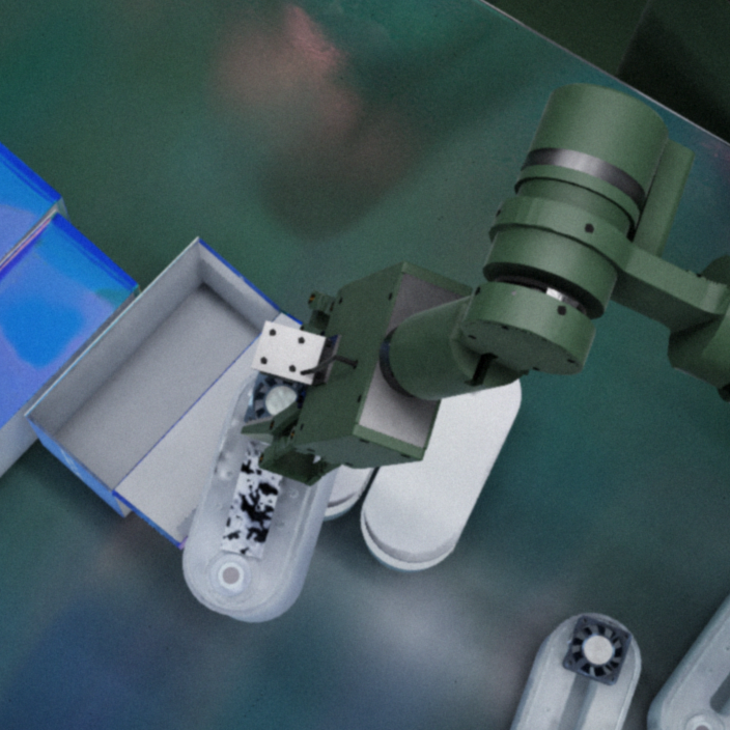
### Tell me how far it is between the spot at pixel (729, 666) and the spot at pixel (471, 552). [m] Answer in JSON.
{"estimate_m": 0.20}

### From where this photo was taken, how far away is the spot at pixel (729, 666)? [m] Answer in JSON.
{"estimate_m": 1.27}

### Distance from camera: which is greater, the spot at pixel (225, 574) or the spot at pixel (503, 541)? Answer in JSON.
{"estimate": "spot at pixel (503, 541)"}

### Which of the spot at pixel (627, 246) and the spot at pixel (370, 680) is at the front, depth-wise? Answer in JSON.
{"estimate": "spot at pixel (627, 246)"}

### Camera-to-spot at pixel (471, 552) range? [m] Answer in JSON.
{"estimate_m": 1.34}

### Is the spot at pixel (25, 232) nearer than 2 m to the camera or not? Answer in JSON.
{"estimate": true}

